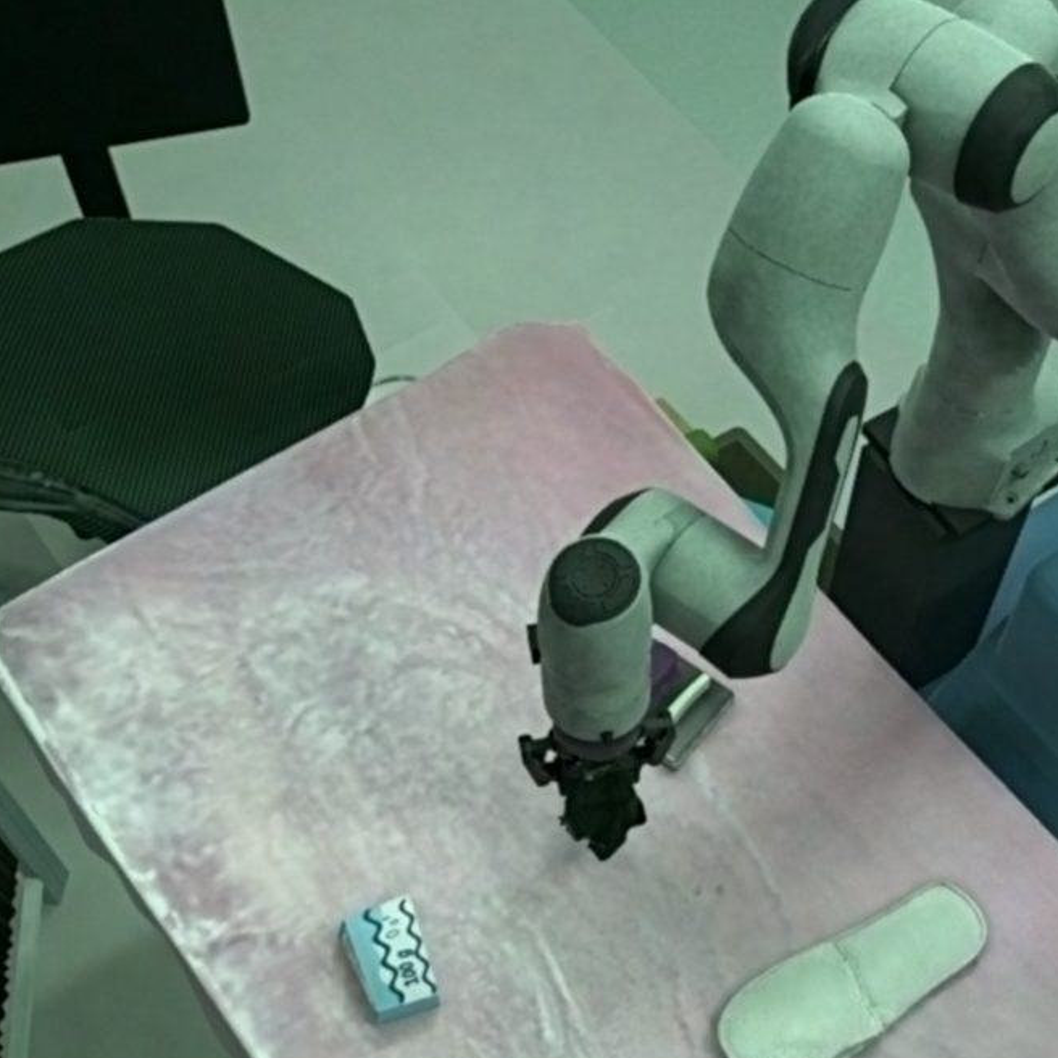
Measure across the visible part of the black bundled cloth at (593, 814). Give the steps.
Real size ≈ 7.4 cm
Endpoints: (572, 836), (632, 777)
Apparent size = √((632 − 572)² + (836 − 777)²) = 84 px
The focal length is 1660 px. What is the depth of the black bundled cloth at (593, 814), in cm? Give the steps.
Distance = focal length × real size ÷ apparent size = 1660 × 7.4 ÷ 84 = 146.2 cm
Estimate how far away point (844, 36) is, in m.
1.167
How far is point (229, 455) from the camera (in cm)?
208.1
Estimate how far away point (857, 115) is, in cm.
111.7
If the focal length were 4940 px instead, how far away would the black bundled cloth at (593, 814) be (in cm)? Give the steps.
Distance = focal length × real size ÷ apparent size = 4940 × 7.4 ÷ 84 = 435.2 cm
